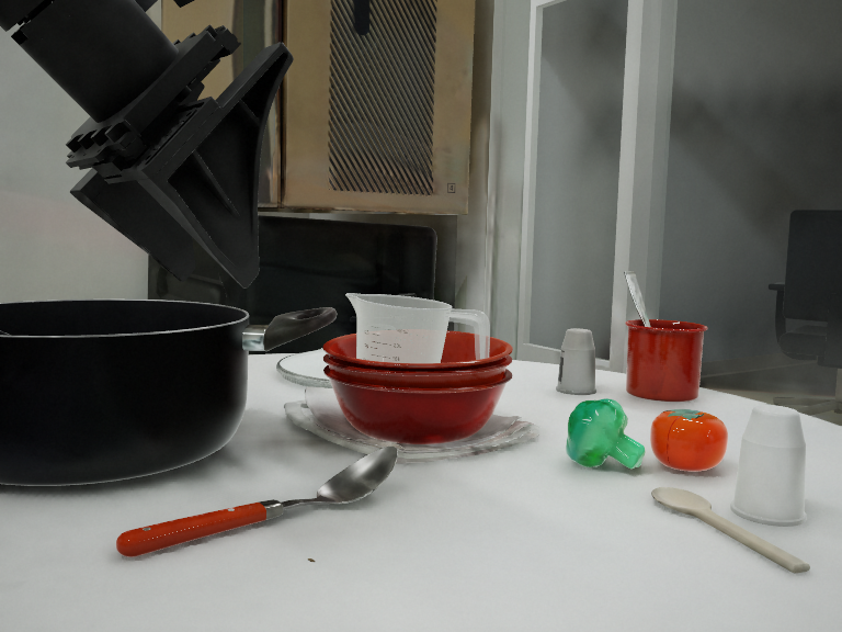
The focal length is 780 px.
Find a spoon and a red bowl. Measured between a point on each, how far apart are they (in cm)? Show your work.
Spoon: at (333, 492), depth ≈ 52.6 cm
Red bowl: at (451, 418), depth ≈ 61.7 cm
Offset in the image plane ≈ 9.1 cm
Depth offset = 61.7 − 52.6 = 9.1 cm
Total distance = √(offset in the image plane² + depth offset²) = √(9.1² + 9.1²) = 12.9 cm
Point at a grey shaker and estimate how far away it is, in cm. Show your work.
Pixel: (580, 348)
Opposite edges: (576, 328), (576, 394)
Apparent span = 394 − 328 = 66 px
Real span ≈ 7.4 cm
Depth = focal length × real span ÷ apparent span = 780 × 7.4 ÷ 66 = 87.5 cm
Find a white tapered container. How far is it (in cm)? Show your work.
Pixel: (781, 478)
Opposite edges: (768, 405), (768, 525)
Apparent span = 525 − 405 = 120 px
Real span ≈ 7.6 cm
Depth = focal length × real span ÷ apparent span = 780 × 7.6 ÷ 120 = 49.4 cm
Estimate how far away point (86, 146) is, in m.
0.40
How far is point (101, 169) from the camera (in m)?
0.39
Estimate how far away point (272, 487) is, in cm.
53.9
